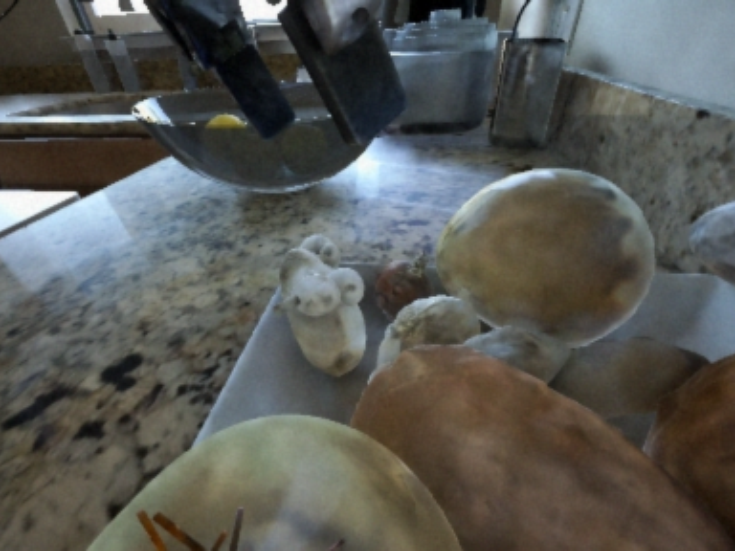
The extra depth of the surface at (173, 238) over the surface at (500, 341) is 199 millimeters.
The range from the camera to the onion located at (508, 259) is 144 millimeters.
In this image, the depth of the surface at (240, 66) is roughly 154 millimeters.
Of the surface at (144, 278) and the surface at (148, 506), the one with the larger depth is the surface at (144, 278).
